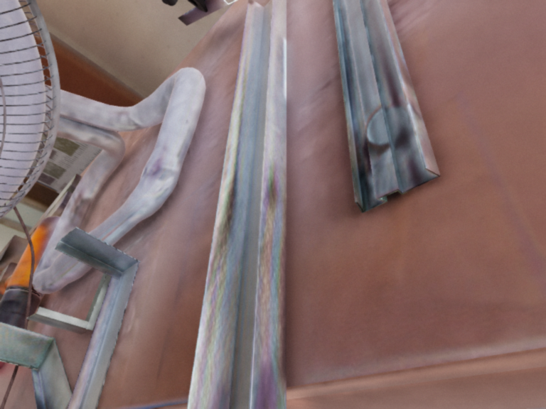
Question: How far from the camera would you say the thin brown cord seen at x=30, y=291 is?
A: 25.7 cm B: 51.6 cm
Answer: B: 51.6 cm

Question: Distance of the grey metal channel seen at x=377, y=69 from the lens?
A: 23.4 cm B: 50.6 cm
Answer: A: 23.4 cm

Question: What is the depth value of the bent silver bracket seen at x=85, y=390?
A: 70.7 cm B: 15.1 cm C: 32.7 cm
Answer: C: 32.7 cm

